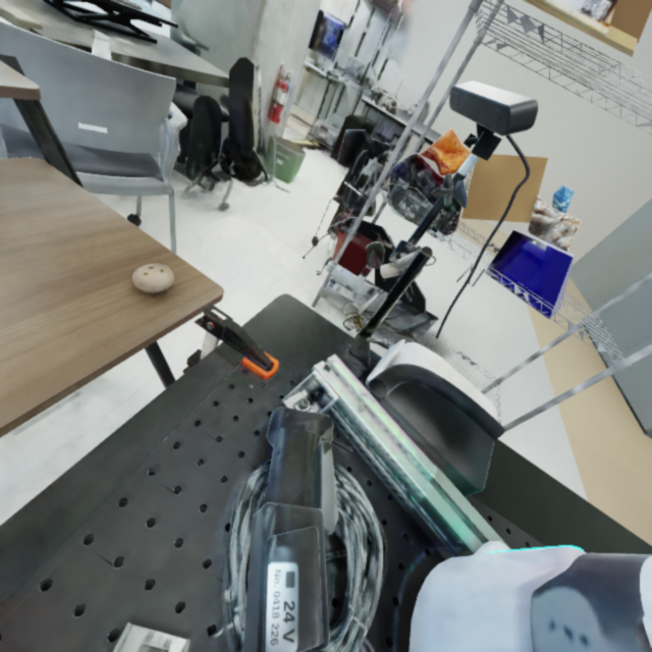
What depth would a depth sensor at the camera report for the beige spotted ball at [156, 278] in millimeters? Just the number.
426

Find which of point [598, 528] and point [126, 224] lies farther from the camera.
point [126, 224]

Which sits closer to the camera, point [68, 331] or the black blocky connector at [291, 601], in this frame?
black blocky connector at [291, 601]

Where along the depth axis is point [52, 104], counting from the camera in millimeters? Just the number.
816

Need depth of point [625, 535] from the camera. Report lengths in millimeters. Just the number.
429

